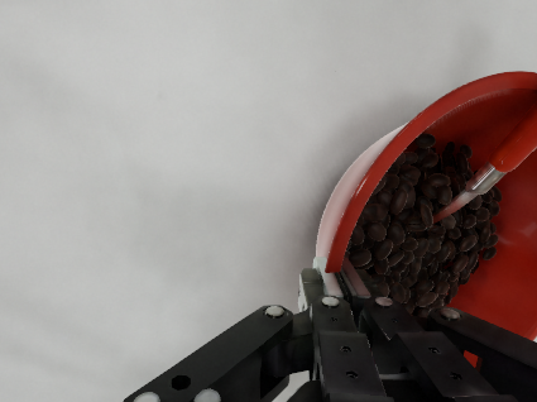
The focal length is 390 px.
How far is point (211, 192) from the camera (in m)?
0.179
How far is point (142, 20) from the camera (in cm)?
14.6
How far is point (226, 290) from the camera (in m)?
0.200
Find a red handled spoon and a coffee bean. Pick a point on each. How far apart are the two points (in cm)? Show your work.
Red handled spoon: pixel (512, 146), depth: about 16.3 cm
Coffee bean: pixel (399, 205), depth: about 18.6 cm
Difference across the image: about 4.4 cm
Depth difference = 18.6 - 16.3 = 2.3 cm
Distance = sqrt(difference across the image^2 + depth difference^2) = sqrt(4.4^2 + 2.3^2) = 5.0 cm
